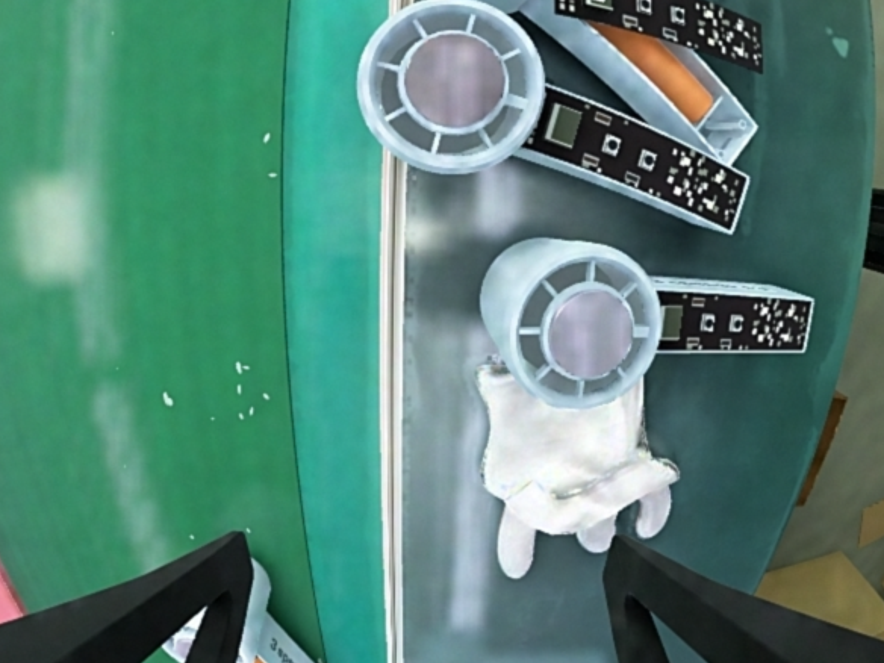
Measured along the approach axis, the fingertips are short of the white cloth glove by 0.112 metres.
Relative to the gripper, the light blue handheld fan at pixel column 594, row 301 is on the right.
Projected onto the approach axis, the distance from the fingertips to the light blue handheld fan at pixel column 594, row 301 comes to 0.062 metres.
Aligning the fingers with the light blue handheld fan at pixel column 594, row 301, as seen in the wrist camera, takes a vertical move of 0.046 metres up.
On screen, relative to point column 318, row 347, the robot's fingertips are lower.
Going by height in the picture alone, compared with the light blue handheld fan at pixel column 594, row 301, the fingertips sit lower.
